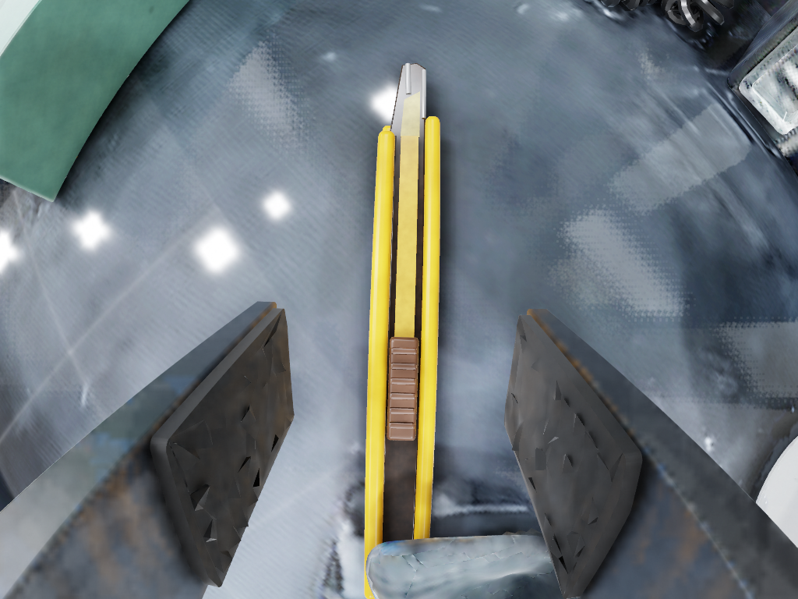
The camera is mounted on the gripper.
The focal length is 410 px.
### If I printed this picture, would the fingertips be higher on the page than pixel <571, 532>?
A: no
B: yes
B: yes

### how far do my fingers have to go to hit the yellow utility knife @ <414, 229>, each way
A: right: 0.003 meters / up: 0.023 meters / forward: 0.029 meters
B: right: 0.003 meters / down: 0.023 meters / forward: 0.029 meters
A: right: 0.003 meters / up: 0.023 meters / forward: 0.029 meters

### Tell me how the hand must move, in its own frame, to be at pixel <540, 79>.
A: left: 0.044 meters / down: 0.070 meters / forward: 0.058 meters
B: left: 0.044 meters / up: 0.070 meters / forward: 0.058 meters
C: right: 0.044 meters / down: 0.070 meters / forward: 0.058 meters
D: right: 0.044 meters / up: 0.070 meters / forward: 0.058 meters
D: right: 0.044 meters / up: 0.070 meters / forward: 0.058 meters

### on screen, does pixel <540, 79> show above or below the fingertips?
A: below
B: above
B: above

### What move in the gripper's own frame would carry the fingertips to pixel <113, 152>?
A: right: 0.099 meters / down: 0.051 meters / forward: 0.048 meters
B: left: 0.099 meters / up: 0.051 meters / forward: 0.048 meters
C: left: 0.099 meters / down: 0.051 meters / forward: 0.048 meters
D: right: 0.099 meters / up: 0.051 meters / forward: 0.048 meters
B: left: 0.099 meters / up: 0.051 meters / forward: 0.048 meters

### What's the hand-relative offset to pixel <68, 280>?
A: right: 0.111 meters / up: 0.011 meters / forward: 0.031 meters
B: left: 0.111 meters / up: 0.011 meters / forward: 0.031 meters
B: left: 0.111 meters / up: 0.011 meters / forward: 0.031 meters

